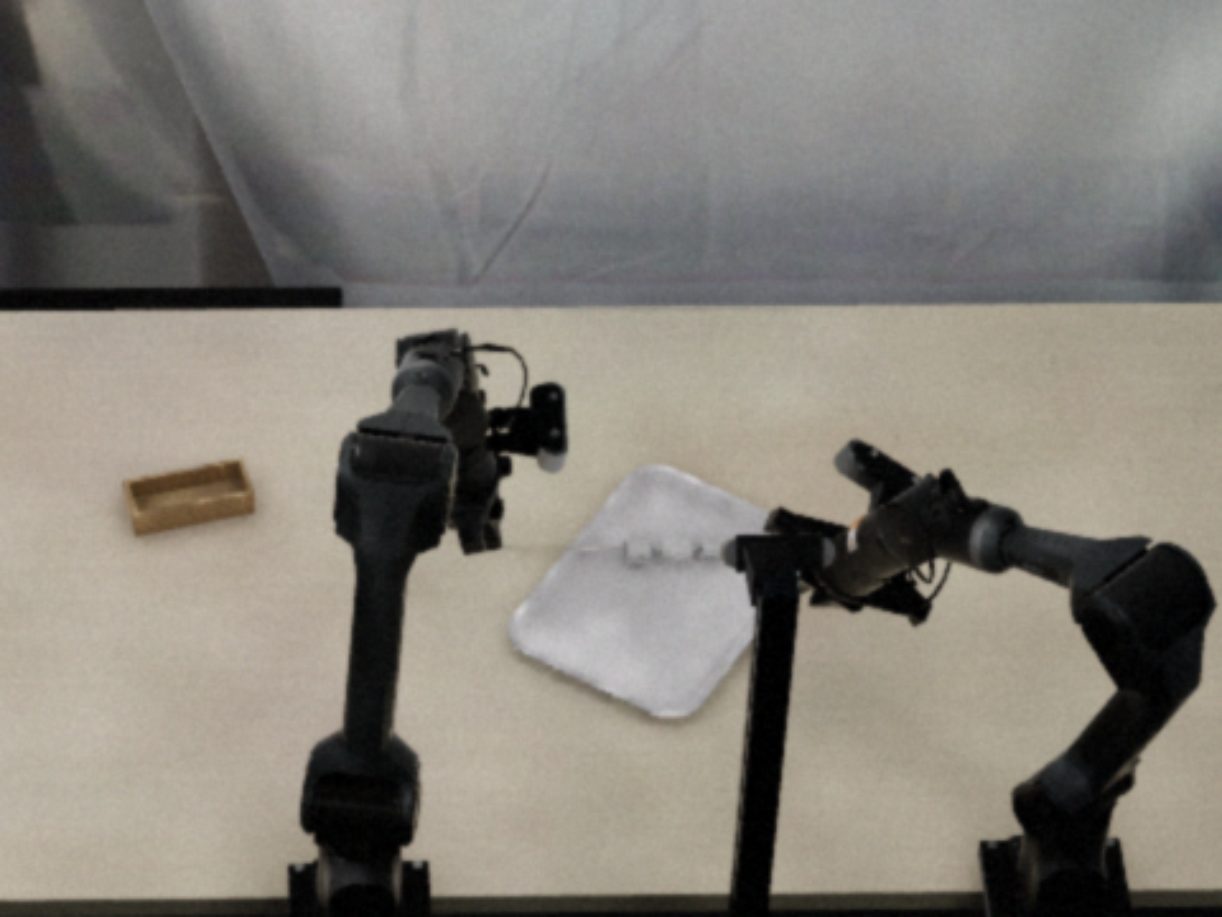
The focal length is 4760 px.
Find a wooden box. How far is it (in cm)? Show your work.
Position in the image: (146, 495)
Edges: (127, 509), (251, 484)
Apparent size = √((251 − 127)² + (509 − 484)²) = 126 px
True size ≈ 12.1 cm
Depth = focal length × true size / apparent size = 4760 × 12.1 / 126 = 457.1 cm
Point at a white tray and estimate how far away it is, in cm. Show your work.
Position in the image: (678, 635)
Edges: (547, 571), (735, 661)
Apparent size = √((735 − 547)² + (661 − 571)²) = 208 px
True size ≈ 20.0 cm
Depth = focal length × true size / apparent size = 4760 × 20.0 / 208 = 457.7 cm
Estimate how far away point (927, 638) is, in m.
4.396
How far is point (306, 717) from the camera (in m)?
4.326
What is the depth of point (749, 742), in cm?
386.7
